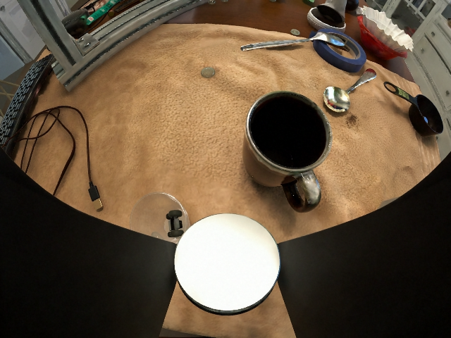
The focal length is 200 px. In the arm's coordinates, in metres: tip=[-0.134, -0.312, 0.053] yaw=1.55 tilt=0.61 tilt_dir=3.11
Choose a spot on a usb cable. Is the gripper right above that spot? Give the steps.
Usb cable: at (95, 195)
Going straight down, the gripper lands at: (224, 240)
Error right in the picture ≈ -0.162 m
Error up in the picture ≈ 0.044 m
Picture right, in the arm's axes = (cos(yaw), sin(yaw)) = (cos(1.55), sin(1.55)) = (0.021, 1.000)
Picture up, in the arm's axes = (-sin(yaw), cos(yaw)) = (-1.000, 0.021)
Move = error right * picture right + error up * picture up = -0.162 * (0.021, 1.000) + 0.044 * (-1.000, 0.021) = (-0.047, -0.161) m
Goal = tip + move = (-0.134, -0.312) + (-0.047, -0.161) = (-0.181, -0.473) m
Distance to move = sqrt((-0.047)^2 + (-0.161)^2) = 0.168 m
Lined up (within 0.02 m)? 0.168 >= 0.02, so no
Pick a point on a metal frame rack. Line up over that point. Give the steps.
Metal frame rack: at (151, 15)
Going straight down, the gripper lands at: (224, 240)
Error right in the picture ≈ -0.143 m
Error up in the picture ≈ 0.381 m
Picture right, in the arm's axes = (cos(yaw), sin(yaw)) = (cos(1.55), sin(1.55)) = (0.021, 1.000)
Picture up, in the arm's axes = (-sin(yaw), cos(yaw)) = (-1.000, 0.021)
Move = error right * picture right + error up * picture up = -0.143 * (0.021, 1.000) + 0.381 * (-1.000, 0.021) = (-0.384, -0.135) m
Goal = tip + move = (-0.134, -0.312) + (-0.384, -0.135) = (-0.518, -0.447) m
Distance to move = sqrt((-0.384)^2 + (-0.135)^2) = 0.407 m
Lined up already (within 0.02 m)? 0.407 >= 0.02, so no
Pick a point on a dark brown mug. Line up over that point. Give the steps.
Dark brown mug: at (285, 134)
Going straight down, the gripper lands at: (224, 240)
Error right in the picture ≈ 0.069 m
Error up in the picture ≈ 0.113 m
Picture right, in the arm's axes = (cos(yaw), sin(yaw)) = (cos(1.55), sin(1.55)) = (0.021, 1.000)
Picture up, in the arm's axes = (-sin(yaw), cos(yaw)) = (-1.000, 0.021)
Move = error right * picture right + error up * picture up = 0.069 * (0.021, 1.000) + 0.113 * (-1.000, 0.021) = (-0.112, 0.071) m
Goal = tip + move = (-0.134, -0.312) + (-0.112, 0.071) = (-0.246, -0.241) m
Distance to move = sqrt((-0.112)^2 + 0.071^2) = 0.133 m
Lined up already (within 0.02 m)? 0.133 >= 0.02, so no
